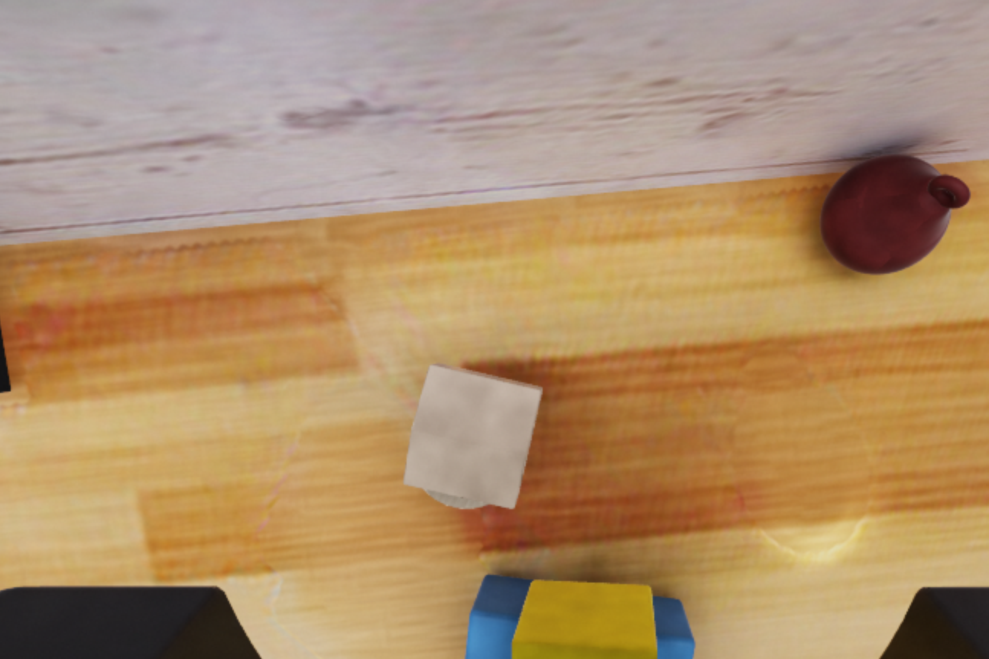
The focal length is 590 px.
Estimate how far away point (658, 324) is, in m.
0.185
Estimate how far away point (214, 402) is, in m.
0.188
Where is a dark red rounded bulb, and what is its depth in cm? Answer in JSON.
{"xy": [893, 220], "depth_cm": 14.8}
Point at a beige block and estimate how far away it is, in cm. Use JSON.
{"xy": [486, 422], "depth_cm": 14.7}
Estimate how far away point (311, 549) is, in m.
0.193
